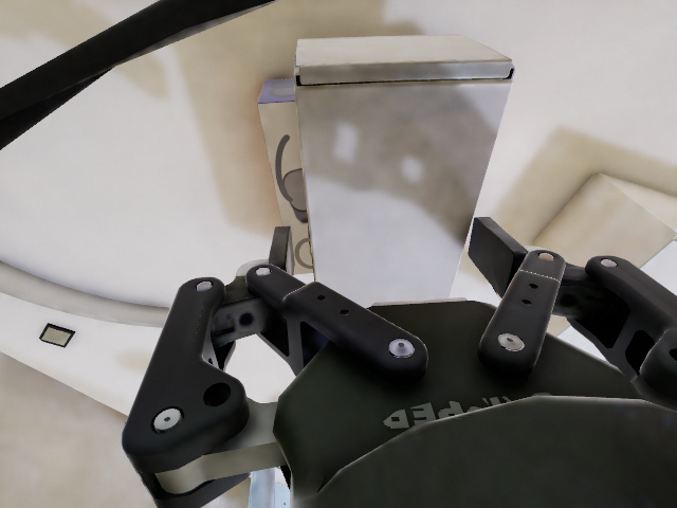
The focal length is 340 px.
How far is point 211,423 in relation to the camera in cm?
6.7

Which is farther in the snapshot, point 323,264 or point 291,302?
point 323,264

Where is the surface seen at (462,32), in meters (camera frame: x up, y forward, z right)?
(0.125, 0.189, 0.070)

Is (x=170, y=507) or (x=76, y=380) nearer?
(x=170, y=507)

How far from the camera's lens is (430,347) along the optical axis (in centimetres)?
8.5

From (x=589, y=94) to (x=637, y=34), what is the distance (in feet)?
0.115

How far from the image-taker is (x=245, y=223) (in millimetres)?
263

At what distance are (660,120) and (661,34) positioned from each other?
61 mm

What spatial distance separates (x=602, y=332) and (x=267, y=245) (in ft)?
0.736

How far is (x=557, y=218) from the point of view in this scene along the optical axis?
0.281 meters

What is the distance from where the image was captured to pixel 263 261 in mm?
130

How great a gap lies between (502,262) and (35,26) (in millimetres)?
254

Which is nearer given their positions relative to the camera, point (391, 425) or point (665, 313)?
point (391, 425)

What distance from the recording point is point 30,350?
0.346 m

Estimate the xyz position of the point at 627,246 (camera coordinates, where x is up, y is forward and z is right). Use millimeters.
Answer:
(5, 225, 194)

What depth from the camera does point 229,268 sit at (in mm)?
293

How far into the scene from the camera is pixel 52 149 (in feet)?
0.699

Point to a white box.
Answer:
(384, 171)

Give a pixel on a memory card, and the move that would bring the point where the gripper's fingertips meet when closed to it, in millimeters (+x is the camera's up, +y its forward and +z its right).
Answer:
[62, 338], offset (-96, 159, -293)
